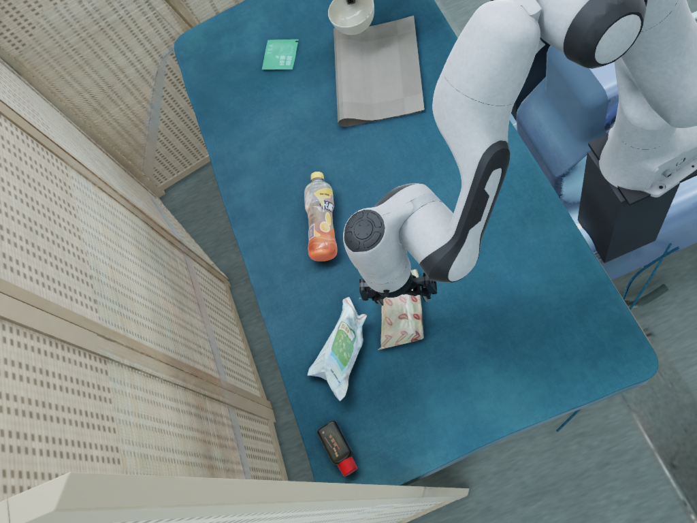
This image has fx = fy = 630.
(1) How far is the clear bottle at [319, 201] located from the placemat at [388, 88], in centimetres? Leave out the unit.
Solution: 37
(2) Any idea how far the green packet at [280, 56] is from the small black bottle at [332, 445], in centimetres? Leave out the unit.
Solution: 104
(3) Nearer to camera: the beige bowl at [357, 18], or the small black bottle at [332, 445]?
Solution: small black bottle
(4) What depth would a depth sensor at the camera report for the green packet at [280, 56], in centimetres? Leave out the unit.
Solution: 172
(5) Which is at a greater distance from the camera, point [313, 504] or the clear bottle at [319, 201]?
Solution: clear bottle at [319, 201]
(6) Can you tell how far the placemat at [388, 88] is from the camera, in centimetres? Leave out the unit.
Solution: 159
